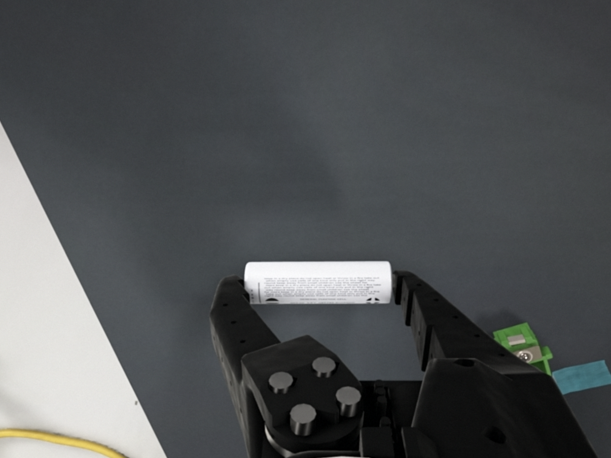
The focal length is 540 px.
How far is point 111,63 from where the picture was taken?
18.9cm

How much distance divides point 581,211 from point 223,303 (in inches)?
5.63

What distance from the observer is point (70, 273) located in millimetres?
234

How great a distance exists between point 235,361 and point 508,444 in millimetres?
68

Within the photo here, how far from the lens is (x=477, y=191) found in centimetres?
20.6

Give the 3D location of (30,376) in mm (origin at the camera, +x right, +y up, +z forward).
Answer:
(-134, -72, 263)

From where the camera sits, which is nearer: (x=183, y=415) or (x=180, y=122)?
(x=180, y=122)

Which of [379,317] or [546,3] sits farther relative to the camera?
[379,317]

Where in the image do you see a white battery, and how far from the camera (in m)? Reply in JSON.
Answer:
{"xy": [365, 288], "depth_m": 0.177}

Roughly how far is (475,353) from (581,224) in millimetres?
105

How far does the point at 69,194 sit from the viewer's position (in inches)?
8.42

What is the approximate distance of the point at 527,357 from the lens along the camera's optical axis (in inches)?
8.80

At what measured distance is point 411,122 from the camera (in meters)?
0.195

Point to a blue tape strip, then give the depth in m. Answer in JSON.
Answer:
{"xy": [590, 379], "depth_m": 0.248}

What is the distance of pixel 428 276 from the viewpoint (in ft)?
0.739

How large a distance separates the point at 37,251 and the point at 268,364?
15.6 centimetres

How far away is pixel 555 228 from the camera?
0.212m

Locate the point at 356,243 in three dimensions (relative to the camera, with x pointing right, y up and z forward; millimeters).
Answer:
(21, -6, 219)

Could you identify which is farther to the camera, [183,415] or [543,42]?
[183,415]
